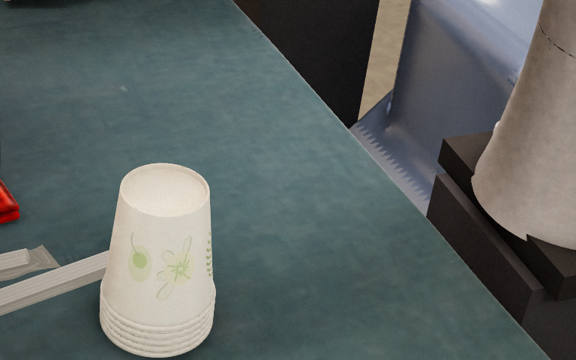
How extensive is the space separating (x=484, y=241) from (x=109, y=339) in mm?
296

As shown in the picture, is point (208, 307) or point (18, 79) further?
point (18, 79)

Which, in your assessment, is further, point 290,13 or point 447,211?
point 290,13

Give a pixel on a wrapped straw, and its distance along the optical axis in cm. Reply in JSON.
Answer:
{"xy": [60, 275], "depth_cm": 73.3}

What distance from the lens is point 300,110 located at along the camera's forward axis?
3.091 ft

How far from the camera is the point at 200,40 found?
1015 mm

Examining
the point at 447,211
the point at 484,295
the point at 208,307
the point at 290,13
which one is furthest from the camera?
the point at 290,13

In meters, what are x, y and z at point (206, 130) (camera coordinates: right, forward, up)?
(-0.065, 0.903, 0.040)

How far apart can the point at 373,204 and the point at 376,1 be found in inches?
17.26

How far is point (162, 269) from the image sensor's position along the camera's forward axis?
0.66 m

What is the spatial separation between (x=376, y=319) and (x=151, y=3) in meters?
0.45

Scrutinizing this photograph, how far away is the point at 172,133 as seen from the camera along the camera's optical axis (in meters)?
0.89

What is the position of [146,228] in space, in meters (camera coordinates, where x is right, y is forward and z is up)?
(-0.081, 0.649, -0.028)

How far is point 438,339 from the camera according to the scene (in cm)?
74.0

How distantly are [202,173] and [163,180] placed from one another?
0.585ft

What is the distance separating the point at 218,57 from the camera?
99.6cm

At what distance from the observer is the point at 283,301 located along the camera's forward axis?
2.465 feet

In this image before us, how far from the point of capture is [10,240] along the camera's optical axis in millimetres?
769
